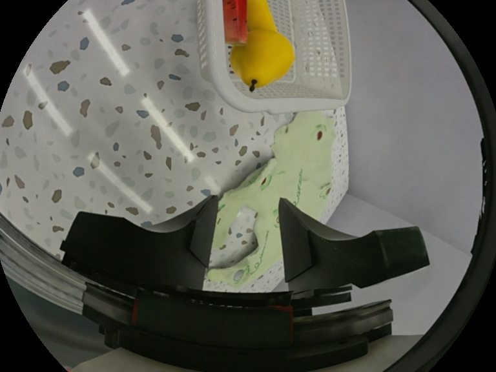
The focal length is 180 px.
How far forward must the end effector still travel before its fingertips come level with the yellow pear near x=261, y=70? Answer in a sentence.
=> It's 10.4 centimetres.
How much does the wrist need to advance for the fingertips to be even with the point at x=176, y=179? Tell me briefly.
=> About 6.1 centimetres, forward only.
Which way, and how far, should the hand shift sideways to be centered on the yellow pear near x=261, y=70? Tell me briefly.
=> Around 1.0 centimetres right.
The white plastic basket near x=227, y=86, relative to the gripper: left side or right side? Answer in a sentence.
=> I'm going with left.
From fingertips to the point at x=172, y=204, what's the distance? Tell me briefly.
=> My estimate: 14.4 centimetres.
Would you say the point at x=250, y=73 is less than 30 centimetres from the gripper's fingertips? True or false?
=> true
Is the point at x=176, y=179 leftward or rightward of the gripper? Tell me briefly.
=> Should be left.
